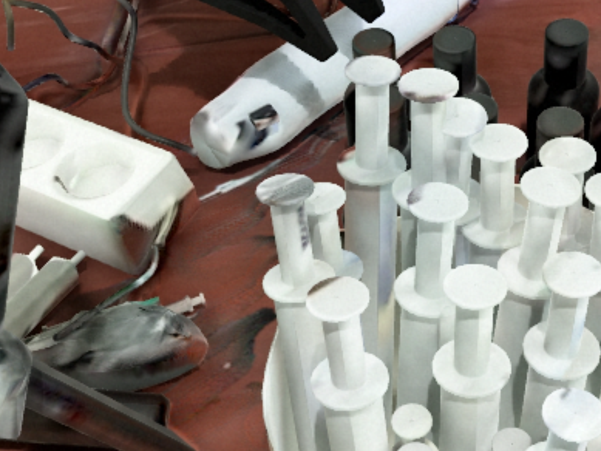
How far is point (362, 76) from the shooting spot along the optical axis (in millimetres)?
420

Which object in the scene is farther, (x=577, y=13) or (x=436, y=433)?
(x=577, y=13)

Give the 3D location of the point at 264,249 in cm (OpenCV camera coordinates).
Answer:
(-1.8, 1.2, 62.2)

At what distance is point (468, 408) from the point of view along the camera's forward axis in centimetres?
39.3

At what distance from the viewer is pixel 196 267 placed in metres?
0.619

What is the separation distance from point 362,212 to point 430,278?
0.058 meters

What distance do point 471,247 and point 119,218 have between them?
0.222 meters

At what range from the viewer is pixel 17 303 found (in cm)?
59.0

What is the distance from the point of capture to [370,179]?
1.437 feet

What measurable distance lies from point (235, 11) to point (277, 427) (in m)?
0.228

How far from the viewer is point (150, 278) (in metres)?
0.618

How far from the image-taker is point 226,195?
651 millimetres

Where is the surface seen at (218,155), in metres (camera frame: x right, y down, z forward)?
(-0.043, -0.037, 0.647)

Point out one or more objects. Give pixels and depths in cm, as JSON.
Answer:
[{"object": "syringes", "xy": [490, 399], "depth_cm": 39.3}]

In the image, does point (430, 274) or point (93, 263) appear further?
point (93, 263)

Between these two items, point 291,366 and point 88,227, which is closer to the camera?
point 291,366

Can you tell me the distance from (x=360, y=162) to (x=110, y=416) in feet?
0.453

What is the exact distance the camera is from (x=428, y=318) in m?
0.406
